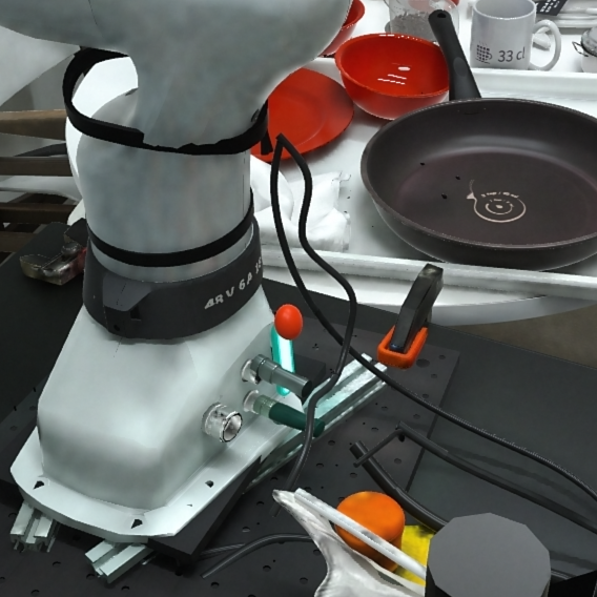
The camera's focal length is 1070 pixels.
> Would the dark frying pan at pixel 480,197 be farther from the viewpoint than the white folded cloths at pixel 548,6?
nope
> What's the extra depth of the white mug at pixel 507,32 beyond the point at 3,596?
Depth difference is 27.1 in.
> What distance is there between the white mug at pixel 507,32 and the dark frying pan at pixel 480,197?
approx 11.4 in
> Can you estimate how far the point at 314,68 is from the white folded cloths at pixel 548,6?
Around 14.0 in.
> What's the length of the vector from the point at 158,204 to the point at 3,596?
approx 10.8 in
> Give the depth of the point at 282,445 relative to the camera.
I'd say 30.3 in.
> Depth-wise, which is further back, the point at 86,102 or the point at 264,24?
the point at 86,102
